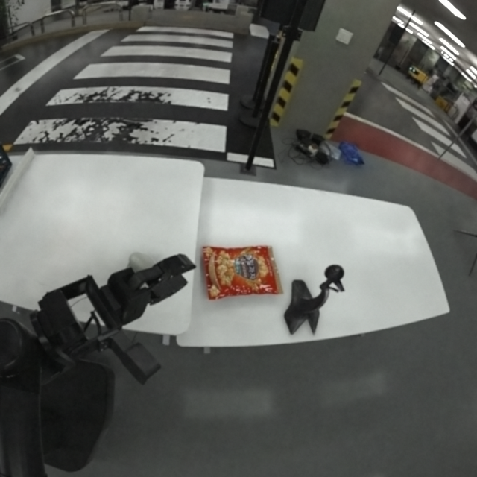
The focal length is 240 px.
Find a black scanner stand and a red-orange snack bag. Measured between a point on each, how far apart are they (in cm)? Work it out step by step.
Black scanner stand: pixel (308, 304), depth ~ 65.8 cm
Red-orange snack bag: pixel (248, 276), depth ~ 67.5 cm
Gap across the image ~ 19.1 cm
Depth gap = 67.5 - 65.8 = 1.7 cm
Distance = sqrt(gap across the image**2 + depth gap**2) = sqrt(19.1**2 + 1.7**2) = 19.2 cm
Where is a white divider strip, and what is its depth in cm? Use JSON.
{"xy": [4, 200], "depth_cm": 60.3}
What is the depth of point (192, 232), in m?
0.713
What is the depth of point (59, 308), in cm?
25.9
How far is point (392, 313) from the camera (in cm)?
75.6
